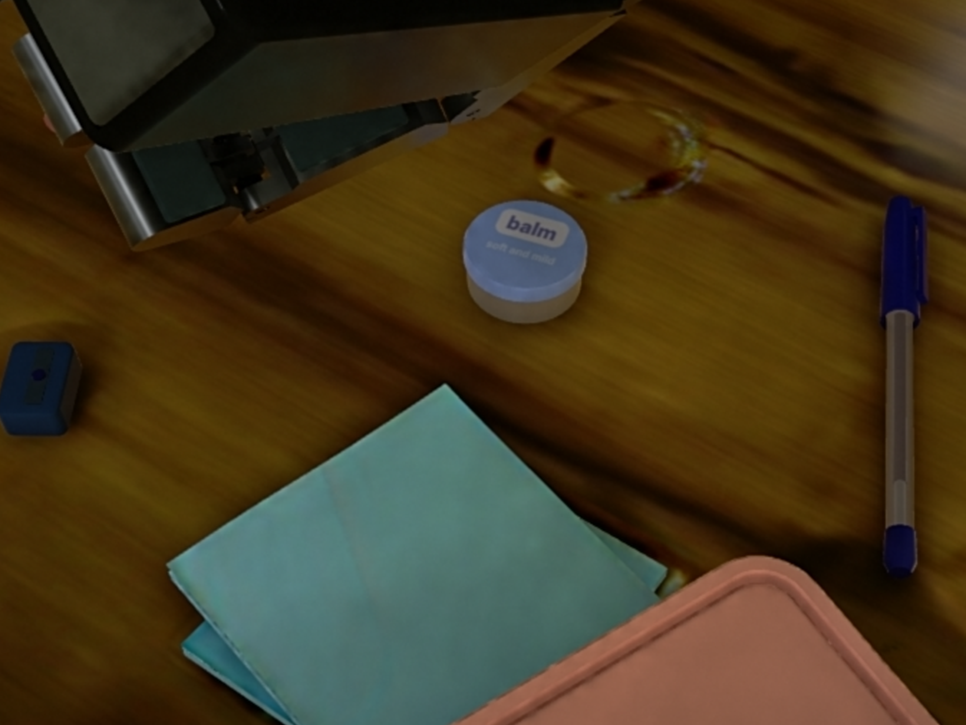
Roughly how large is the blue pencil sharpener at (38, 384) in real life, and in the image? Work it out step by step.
Physical size ≈ 2.9 cm
Edges: (27, 436), (49, 341)
Size in pixels = √((49 - 27)² + (436 - 341)²) = 98 px
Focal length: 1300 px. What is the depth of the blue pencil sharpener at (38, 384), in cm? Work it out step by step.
Depth = focal length × physical size / size in pixels = 1300 × 2.9 / 98 = 38.5 cm
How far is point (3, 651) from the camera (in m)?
0.34
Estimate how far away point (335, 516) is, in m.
0.35
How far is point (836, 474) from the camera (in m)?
0.38
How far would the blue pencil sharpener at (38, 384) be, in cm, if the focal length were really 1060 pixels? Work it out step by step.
Depth = focal length × physical size / size in pixels = 1060 × 2.9 / 98 = 31.4 cm
